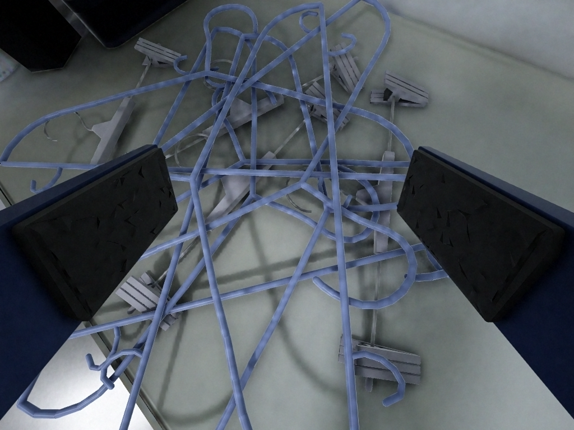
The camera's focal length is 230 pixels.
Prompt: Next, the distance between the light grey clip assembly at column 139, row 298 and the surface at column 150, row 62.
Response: That's roughly 30.2 cm.

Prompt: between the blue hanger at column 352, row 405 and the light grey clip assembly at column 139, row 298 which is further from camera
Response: That would be the light grey clip assembly.

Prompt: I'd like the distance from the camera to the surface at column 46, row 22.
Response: That's 32.2 cm.

